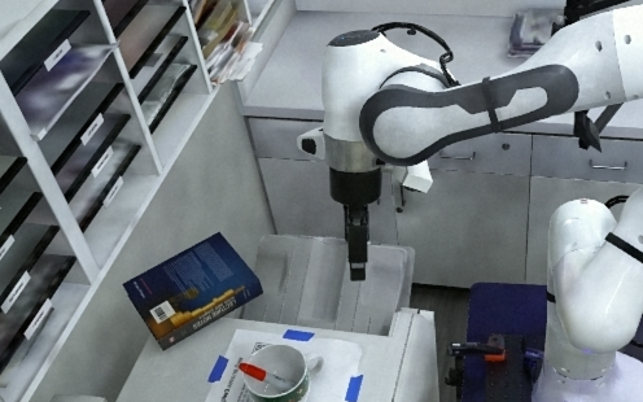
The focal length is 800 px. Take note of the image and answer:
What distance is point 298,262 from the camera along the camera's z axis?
1.828 metres

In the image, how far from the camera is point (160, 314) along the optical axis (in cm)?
169.8

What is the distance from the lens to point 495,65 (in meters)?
2.502

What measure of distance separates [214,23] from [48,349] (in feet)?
2.553

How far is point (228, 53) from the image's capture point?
1690 millimetres

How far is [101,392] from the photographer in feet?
6.276

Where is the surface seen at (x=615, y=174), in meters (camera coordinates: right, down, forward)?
(0.882, -0.080, 2.312)

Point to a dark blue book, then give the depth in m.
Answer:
(196, 291), 1.728 m

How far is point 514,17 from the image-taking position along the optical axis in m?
2.654

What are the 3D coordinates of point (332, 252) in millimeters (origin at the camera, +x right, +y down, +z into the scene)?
(28, 118, 1832)

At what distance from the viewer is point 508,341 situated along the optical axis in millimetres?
1490

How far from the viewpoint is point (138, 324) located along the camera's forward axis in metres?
2.050
